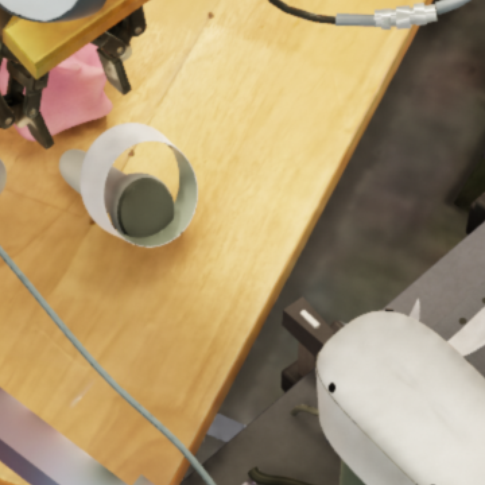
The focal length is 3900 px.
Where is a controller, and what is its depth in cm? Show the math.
Position in the image: (140, 222)
Opposite edges: (101, 134), (175, 238)
Size in the image = √((175 - 101)² + (238 - 134)²) = 128 px
Actual size ≈ 9.3 cm
Distance = focal length · actual size / size in the image = 3900 · 9.3 / 128 = 283.4 cm
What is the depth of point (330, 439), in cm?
263.1
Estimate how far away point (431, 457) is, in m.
2.551
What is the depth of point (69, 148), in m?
2.882
